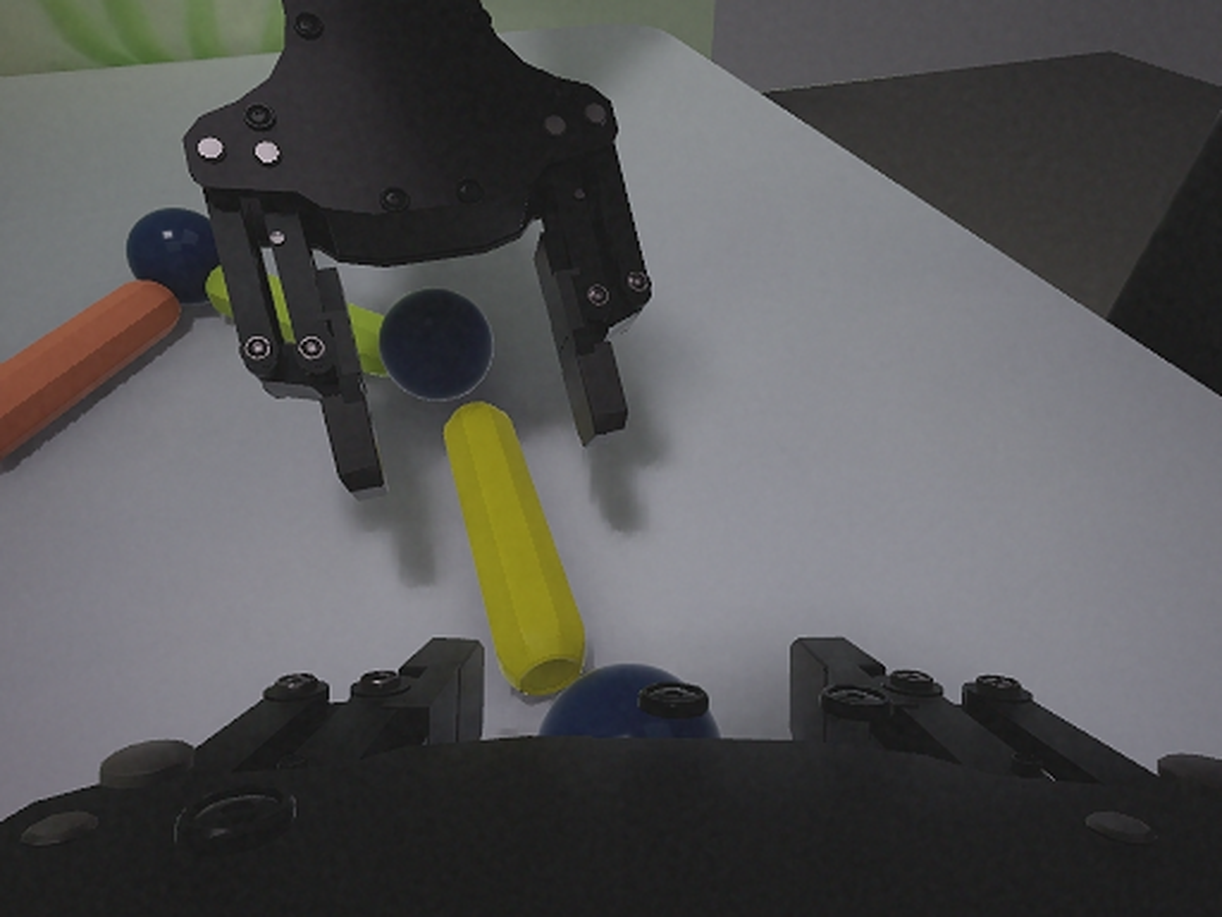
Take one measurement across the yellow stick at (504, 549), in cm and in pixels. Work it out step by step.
Physical size ≈ 1.9 cm
Endpoints: (472, 557), (553, 537)
Apparent size = √((553 - 472)² + (557 - 537)²) = 83 px
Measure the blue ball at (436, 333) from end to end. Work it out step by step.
Physical size ≈ 3.3 cm
Endpoints: (436, 286), (436, 400)
Apparent size = 400 - 286 = 114 px
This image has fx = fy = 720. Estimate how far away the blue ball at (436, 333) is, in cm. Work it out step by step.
Depth = focal length · physical size / apparent size = 720 · 3.3 / 114 = 20.8 cm
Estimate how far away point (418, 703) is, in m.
0.083
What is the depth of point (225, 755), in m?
0.068
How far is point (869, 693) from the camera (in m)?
0.063
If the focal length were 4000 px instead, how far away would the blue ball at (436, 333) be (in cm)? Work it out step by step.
Depth = focal length · physical size / apparent size = 4000 · 3.3 / 114 = 115.8 cm
